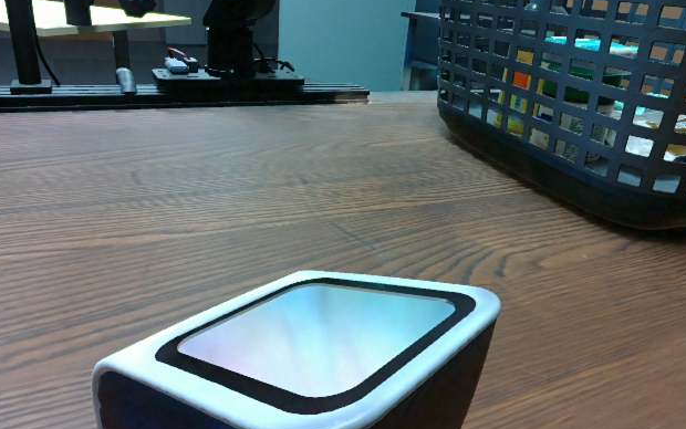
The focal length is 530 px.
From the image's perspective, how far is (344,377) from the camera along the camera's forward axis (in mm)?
189

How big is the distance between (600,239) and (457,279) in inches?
5.95

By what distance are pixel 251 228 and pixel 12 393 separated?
7.51 inches

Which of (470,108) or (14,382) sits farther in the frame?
(470,108)

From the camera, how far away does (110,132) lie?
579 mm

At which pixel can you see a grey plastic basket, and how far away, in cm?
(585,186), 44.1 cm

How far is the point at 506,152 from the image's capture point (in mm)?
536

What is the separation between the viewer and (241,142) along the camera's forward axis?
22.95 inches

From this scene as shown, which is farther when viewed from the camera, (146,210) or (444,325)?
(146,210)

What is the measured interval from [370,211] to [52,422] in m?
0.275

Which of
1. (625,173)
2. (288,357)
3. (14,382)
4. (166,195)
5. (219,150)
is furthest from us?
(219,150)

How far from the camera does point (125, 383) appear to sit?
161 mm

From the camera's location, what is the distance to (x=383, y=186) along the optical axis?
49.2 centimetres

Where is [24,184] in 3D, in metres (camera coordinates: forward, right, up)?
(0.434, -0.259, 0.025)

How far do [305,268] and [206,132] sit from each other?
12.63 inches

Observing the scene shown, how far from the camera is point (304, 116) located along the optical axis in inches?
27.85

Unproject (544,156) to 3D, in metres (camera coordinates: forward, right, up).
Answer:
(0.478, 0.183, 0.053)

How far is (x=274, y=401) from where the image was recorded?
0.400 ft
